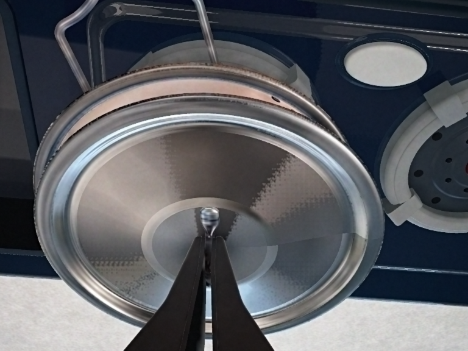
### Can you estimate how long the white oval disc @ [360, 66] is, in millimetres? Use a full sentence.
At its longest, the white oval disc @ [360, 66] measures roughly 29 mm.

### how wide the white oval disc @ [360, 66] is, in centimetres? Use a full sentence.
The true width of the white oval disc @ [360, 66] is 1.6 cm.

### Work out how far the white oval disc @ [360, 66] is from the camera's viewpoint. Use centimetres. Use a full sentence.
The camera sees the white oval disc @ [360, 66] at a depth of 16.9 cm.

